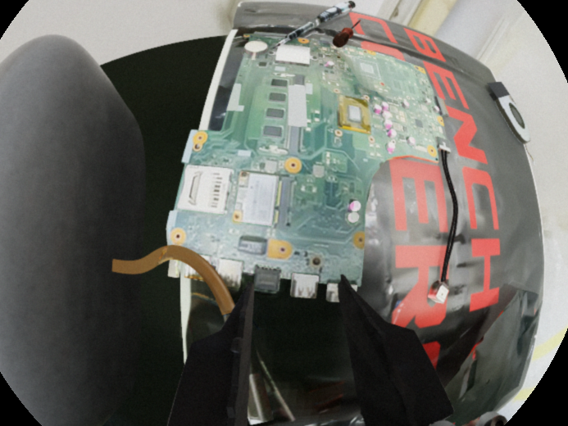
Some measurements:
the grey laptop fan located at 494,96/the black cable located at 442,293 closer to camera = black cable
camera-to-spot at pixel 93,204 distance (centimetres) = 12.8
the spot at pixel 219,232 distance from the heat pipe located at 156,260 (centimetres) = 4.0
